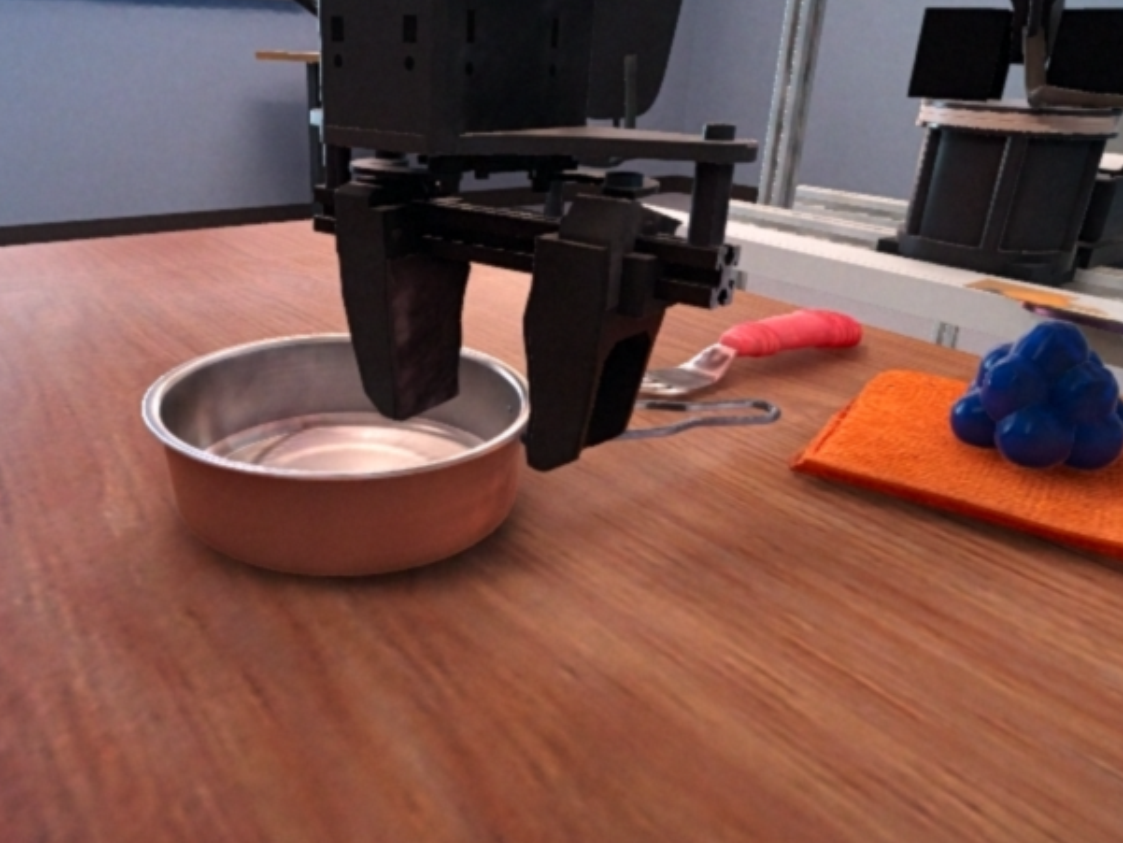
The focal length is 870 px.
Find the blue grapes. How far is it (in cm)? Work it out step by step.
Position in the image: (1066, 414)
Endpoints: (1022, 466), (1079, 329)
Apparent size = √((1079 − 1022)² + (466 − 329)²) = 148 px
Physical size ≈ 4.1 cm
Distance from the camera = focal length × physical size ÷ apparent size = 870 × 4.1 ÷ 148 = 24.1 cm
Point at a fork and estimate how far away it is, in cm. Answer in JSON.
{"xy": [808, 324], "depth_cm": 34.6}
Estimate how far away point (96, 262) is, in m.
0.48
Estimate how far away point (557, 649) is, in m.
0.18
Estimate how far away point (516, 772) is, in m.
0.15
